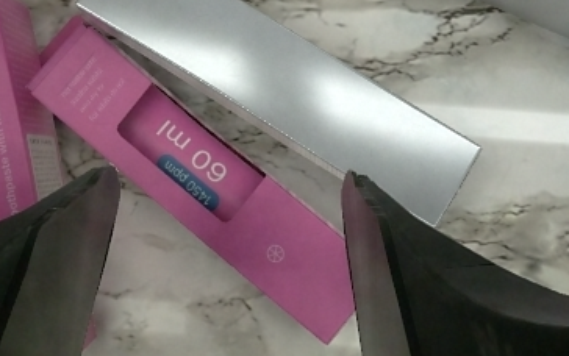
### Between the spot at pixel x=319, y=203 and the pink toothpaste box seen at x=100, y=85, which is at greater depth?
My answer is the spot at pixel x=319, y=203.

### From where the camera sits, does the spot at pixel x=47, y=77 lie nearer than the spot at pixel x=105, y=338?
yes

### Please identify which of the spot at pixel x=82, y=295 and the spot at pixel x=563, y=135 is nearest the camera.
The spot at pixel x=82, y=295 is the nearer one.

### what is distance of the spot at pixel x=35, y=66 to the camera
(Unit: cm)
Somewhere near 23.6 centimetres.

